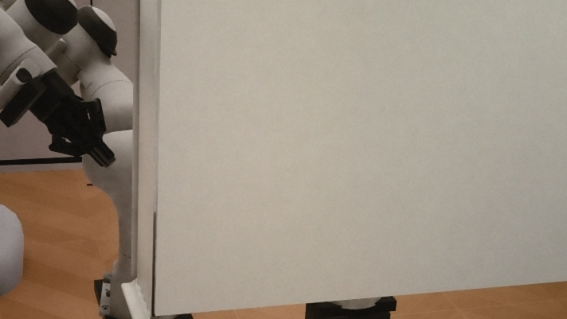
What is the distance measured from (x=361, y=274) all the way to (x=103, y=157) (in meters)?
0.54

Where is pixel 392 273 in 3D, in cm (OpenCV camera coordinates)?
(14.7, 15.4, 154.3)

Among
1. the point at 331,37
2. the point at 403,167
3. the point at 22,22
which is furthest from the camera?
the point at 22,22

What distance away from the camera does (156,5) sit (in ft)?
4.36

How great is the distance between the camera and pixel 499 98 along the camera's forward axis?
1.49 m

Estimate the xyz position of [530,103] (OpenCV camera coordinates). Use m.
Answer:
(0.327, -0.075, 1.509)

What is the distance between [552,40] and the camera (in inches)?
58.42

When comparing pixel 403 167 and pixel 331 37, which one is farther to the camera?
pixel 403 167

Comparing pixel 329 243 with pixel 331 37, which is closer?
pixel 331 37

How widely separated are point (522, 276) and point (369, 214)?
26.4 cm

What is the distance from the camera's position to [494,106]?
1.50 meters

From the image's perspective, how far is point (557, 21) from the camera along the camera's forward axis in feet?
4.84

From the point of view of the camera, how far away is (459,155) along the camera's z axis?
150.7 centimetres

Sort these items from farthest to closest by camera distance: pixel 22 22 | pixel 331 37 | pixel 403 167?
pixel 22 22 > pixel 403 167 > pixel 331 37

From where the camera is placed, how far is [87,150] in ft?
6.10

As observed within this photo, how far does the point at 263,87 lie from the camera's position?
4.570 ft

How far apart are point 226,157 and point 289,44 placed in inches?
6.32

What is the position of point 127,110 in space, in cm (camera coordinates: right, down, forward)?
(-30.4, -9.6, 222.3)

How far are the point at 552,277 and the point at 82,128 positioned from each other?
774mm

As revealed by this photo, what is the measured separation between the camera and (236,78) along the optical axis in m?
1.38

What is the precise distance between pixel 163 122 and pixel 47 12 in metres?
0.61

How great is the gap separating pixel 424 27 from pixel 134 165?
42.4 cm

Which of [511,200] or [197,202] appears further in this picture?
[511,200]
